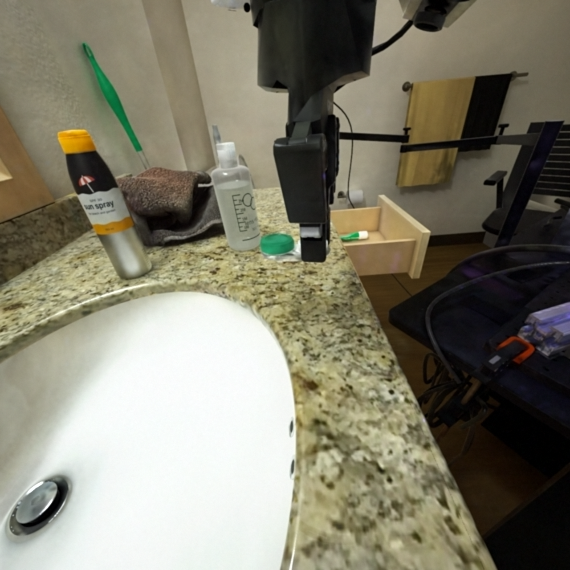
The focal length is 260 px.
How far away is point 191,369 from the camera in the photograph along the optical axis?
374 mm

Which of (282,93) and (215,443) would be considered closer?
(215,443)

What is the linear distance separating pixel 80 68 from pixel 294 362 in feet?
2.879

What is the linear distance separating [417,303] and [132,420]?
1.594 feet

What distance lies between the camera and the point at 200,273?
0.385m

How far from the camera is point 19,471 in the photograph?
12.66 inches

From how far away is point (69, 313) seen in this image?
1.103ft

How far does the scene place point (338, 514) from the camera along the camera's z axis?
144 millimetres

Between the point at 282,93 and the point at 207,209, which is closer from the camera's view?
the point at 207,209

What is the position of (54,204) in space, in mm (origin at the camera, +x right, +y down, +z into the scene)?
(-455, -159, 507)

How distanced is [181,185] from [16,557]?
0.511 m

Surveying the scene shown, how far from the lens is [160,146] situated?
1008mm

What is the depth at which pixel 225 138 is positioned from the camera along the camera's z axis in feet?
5.580

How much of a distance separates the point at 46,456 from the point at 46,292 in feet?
0.718

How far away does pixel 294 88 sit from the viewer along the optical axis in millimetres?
150

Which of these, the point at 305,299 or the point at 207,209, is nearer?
the point at 305,299

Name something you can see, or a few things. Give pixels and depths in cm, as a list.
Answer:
- drain stopper (46, 501): 28.0 cm
- cord (513, 270): 42.7 cm
- bottle (117, 235): 35.2 cm

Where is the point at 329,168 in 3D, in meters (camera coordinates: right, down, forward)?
(0.031, -0.082, 0.182)
